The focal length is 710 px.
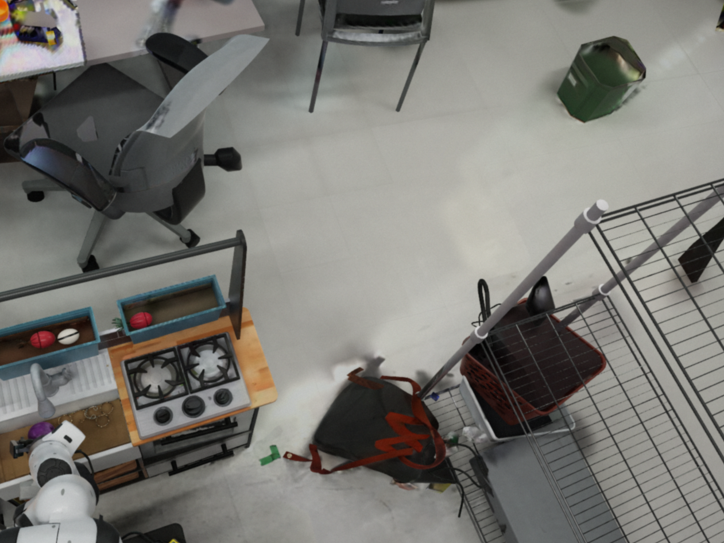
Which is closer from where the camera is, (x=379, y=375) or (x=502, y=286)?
(x=379, y=375)

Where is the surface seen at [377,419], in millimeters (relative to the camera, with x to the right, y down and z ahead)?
(53, 506, 2418)

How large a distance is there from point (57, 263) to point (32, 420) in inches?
34.50

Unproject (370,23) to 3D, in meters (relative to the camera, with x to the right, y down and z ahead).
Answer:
(0.032, -0.976, 2.774)

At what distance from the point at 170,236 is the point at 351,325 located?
779 mm

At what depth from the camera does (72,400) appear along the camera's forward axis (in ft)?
5.99

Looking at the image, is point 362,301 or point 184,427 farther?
point 362,301

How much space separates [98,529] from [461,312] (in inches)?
72.08

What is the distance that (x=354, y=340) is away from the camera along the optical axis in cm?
268.4

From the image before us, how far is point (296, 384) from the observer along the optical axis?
100.83 inches

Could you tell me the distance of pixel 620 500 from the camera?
2609mm

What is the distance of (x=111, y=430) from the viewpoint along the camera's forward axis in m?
1.90

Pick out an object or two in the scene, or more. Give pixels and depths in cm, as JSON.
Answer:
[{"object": "blue planter box", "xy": [197, 298], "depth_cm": 188.8}, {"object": "grey faucet spout", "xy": [46, 405], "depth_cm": 165.2}]

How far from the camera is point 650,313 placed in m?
1.32

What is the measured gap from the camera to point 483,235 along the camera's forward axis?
3018 millimetres

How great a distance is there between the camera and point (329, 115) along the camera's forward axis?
3140 mm

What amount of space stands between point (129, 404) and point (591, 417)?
175.4 cm

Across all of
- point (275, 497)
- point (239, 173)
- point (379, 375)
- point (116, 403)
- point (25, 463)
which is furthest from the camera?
point (239, 173)
